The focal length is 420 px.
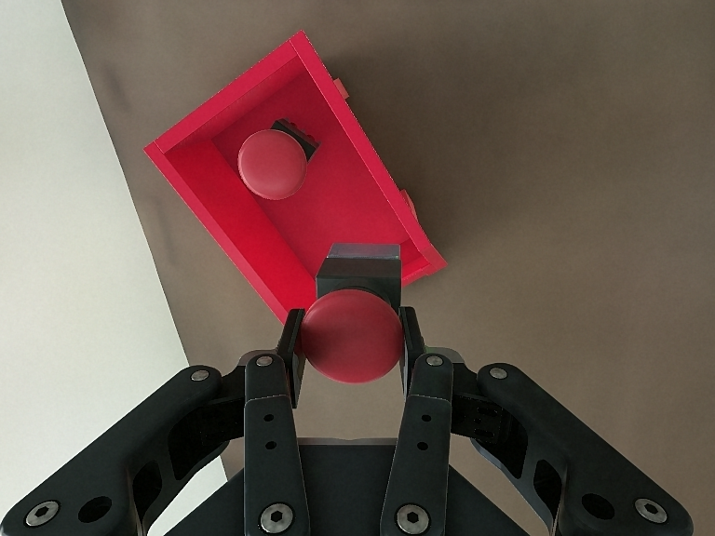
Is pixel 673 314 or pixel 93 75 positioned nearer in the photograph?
pixel 93 75

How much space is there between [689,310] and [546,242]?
14.2 cm

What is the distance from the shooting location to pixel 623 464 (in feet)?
0.309

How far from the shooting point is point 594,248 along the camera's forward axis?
1.105 feet

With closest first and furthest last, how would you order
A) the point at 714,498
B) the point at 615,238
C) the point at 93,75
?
the point at 93,75, the point at 615,238, the point at 714,498

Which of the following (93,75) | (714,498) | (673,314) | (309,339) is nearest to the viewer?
(309,339)

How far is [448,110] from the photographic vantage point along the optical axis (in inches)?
11.77

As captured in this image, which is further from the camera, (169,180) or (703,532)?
(703,532)

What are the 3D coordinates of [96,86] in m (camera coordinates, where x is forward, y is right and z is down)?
(0.300, -0.185, -0.129)

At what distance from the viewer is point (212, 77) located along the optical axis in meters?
0.294

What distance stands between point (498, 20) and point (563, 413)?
264mm

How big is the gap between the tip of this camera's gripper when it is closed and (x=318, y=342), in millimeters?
23

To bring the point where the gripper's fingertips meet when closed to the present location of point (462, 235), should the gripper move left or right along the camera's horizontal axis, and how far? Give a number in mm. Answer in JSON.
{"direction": "right", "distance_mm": 85}

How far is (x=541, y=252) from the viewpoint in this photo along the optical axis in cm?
33.9

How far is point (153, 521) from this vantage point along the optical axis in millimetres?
109

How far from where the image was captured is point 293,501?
8.1 cm

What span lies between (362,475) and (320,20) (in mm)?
281

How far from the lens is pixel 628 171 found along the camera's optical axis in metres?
0.313

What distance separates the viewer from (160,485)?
0.364ft

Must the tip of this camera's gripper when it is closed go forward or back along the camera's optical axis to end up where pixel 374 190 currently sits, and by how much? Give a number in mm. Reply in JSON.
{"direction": "forward", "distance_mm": 140}

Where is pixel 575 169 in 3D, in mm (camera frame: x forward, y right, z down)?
(313, 162, -73)

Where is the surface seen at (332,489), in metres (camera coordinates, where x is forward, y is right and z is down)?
(0.092, -0.005, 0.048)

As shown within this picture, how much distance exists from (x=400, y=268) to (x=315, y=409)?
26.5cm

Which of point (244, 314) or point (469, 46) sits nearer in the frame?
point (469, 46)

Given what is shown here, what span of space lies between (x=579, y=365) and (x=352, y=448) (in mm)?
346

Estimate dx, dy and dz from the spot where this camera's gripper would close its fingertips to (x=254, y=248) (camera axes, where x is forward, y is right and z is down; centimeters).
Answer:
(10.4, -6.7, -3.7)
